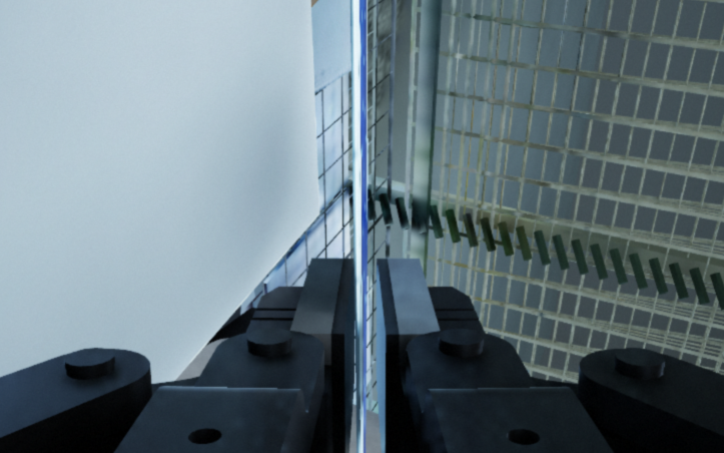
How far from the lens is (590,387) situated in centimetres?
8.6

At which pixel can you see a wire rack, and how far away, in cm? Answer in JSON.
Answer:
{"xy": [610, 240], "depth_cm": 120.4}

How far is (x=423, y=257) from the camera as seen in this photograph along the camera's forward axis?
1.317 meters

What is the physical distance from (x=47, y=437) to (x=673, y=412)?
5.8 centimetres

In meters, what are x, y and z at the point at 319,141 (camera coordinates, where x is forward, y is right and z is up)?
(1.076, -0.053, 0.107)

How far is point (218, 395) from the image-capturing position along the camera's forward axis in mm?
71

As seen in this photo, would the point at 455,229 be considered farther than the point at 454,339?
Yes

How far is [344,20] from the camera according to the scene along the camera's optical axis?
3.265 ft

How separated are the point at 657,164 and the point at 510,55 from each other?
240 mm

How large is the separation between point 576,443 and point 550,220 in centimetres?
118.0

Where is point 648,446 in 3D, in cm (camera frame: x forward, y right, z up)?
(8.1, 2.7, -2.1)

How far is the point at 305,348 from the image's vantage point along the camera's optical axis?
9.5 cm

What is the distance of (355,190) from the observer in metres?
0.097

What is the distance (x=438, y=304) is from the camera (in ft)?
0.408

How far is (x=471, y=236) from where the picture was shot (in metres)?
1.248

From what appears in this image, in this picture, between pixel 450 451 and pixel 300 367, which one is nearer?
pixel 450 451

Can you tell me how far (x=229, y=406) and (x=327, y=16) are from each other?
91.7 cm

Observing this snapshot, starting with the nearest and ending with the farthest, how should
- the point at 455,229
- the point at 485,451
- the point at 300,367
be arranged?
the point at 485,451
the point at 300,367
the point at 455,229
